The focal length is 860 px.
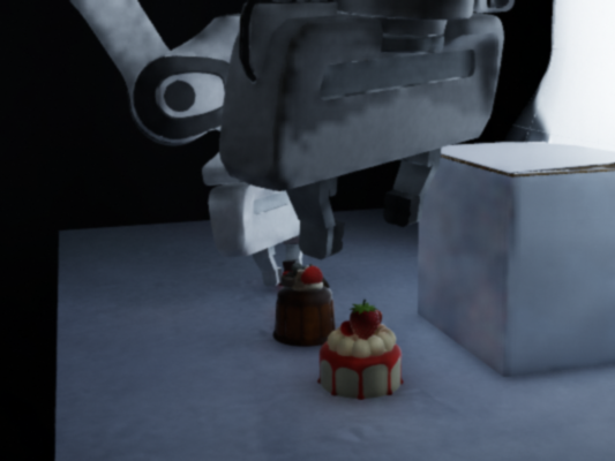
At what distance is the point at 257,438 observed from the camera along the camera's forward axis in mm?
596

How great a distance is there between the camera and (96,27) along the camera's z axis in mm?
978

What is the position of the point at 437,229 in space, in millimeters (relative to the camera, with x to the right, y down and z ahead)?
(122, -1, 801)

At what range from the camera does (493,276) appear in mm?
701

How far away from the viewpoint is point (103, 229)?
129.3cm

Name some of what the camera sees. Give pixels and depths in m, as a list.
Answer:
- chocolate cake (297,297): 0.773 m
- cardboard box (490,242): 0.701 m
- strawberry cake (353,353): 0.661 m

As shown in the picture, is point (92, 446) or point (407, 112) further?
point (92, 446)

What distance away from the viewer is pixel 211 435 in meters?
0.603

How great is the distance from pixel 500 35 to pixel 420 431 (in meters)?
0.281

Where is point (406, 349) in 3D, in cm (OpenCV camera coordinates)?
(8.9, 10.7, 76.6)

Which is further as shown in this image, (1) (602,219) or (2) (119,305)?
(2) (119,305)

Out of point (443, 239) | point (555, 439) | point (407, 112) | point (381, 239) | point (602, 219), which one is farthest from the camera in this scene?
point (381, 239)

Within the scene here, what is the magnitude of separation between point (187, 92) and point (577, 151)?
39.2 centimetres

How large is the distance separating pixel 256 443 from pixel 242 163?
27.6 centimetres

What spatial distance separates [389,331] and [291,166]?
333 millimetres

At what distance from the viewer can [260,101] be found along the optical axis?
0.366 m

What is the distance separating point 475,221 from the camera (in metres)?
0.724

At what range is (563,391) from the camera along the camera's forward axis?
26.34 inches
